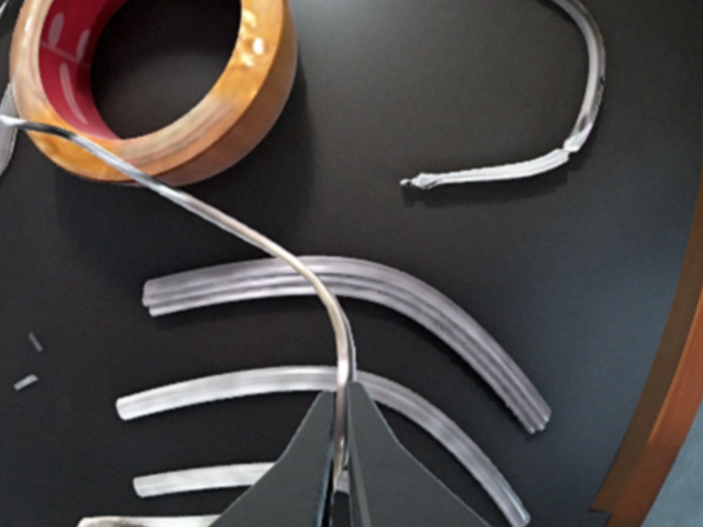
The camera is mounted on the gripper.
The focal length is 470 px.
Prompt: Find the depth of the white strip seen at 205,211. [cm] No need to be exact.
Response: 10 centimeters.

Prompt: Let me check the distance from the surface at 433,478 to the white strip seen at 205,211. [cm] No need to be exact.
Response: 7 centimeters.

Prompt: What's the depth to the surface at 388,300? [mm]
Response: 174 millimeters.

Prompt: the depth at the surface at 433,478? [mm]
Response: 66 millimeters.

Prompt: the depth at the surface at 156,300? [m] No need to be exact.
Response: 0.17 meters.

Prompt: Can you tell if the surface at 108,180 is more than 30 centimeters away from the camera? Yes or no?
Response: No.

